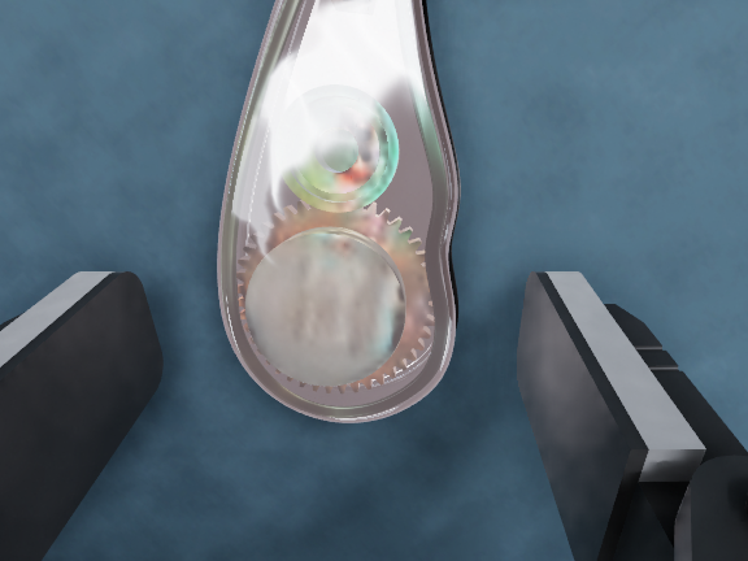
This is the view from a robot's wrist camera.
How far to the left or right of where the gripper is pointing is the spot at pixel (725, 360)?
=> The side-to-side move that centers the gripper on the spot at pixel (725, 360) is 7 cm right.
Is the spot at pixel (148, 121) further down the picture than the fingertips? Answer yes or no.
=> No.
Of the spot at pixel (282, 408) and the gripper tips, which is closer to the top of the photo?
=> The gripper tips are nearer the top of the photo than the spot at pixel (282, 408).
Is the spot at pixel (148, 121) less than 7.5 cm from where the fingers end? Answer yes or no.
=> yes
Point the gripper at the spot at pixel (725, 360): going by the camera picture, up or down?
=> To line up on the spot at pixel (725, 360), the camera view shows the gripper should go down.
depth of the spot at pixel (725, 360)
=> The spot at pixel (725, 360) is at a depth of 10 cm.
